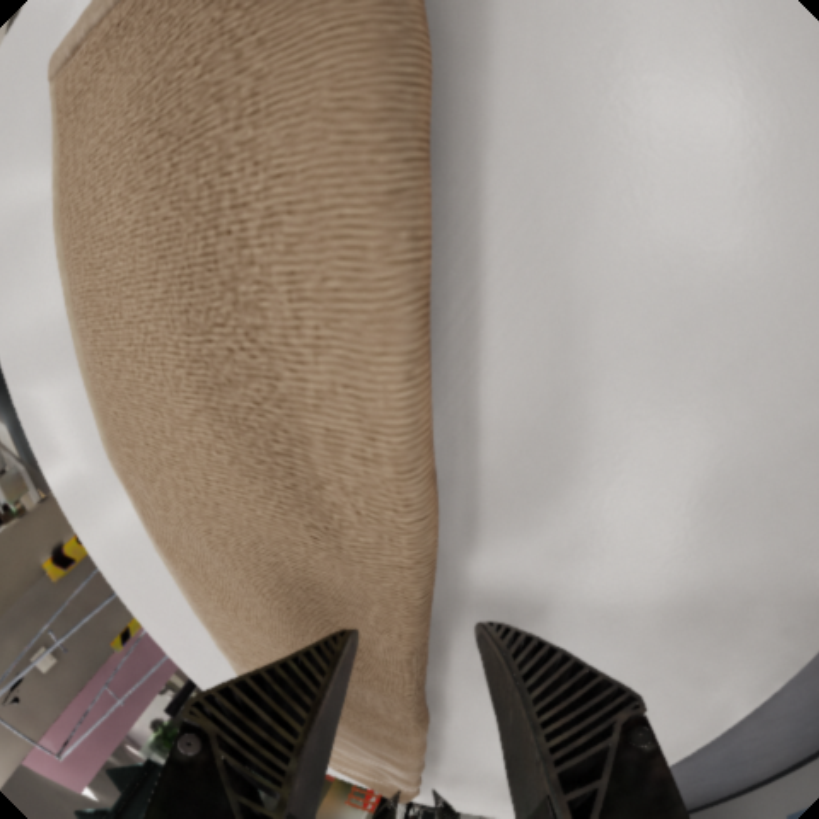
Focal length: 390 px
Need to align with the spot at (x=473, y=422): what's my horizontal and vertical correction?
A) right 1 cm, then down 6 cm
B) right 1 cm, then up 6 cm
B) right 1 cm, then up 6 cm
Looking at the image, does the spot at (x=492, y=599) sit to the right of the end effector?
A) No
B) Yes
B) Yes
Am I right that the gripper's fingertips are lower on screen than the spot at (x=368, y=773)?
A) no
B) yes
A) no
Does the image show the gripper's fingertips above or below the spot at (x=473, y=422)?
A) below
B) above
A) below
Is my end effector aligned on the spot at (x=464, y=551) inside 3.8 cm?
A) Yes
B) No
A) Yes
